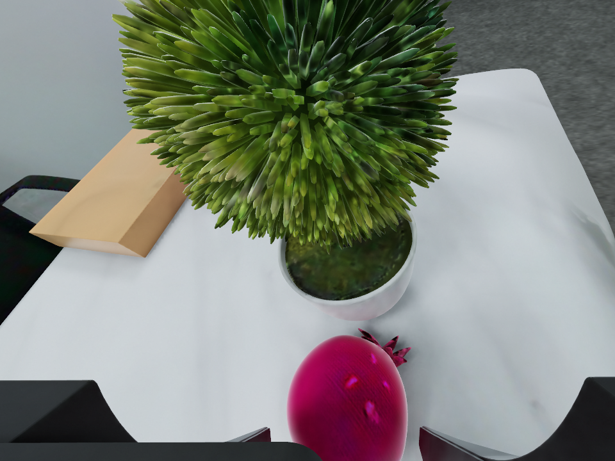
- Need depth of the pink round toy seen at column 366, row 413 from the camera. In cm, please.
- Roughly 12.9 cm.
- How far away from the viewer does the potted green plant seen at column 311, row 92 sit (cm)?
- Approximately 6.8 cm.
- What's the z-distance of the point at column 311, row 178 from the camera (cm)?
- Maybe 7.5 cm.
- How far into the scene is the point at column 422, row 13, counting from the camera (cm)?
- 7.1 cm, roughly.
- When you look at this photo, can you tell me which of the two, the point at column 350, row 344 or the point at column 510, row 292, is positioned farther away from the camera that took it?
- That would be the point at column 510, row 292.
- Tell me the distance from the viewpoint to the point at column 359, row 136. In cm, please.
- Somewhere near 6.8 cm.
